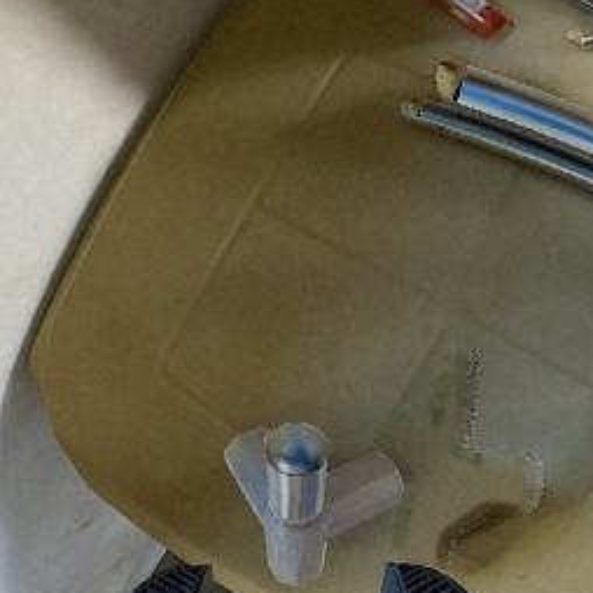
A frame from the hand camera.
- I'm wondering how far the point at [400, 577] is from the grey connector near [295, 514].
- Approx. 2.7 inches
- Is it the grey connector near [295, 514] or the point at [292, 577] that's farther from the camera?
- The point at [292, 577]
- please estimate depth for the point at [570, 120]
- Approx. 6.9 inches
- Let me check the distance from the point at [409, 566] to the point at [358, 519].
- Approx. 3.0 inches
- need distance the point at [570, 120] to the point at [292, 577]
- Approx. 9.6 inches
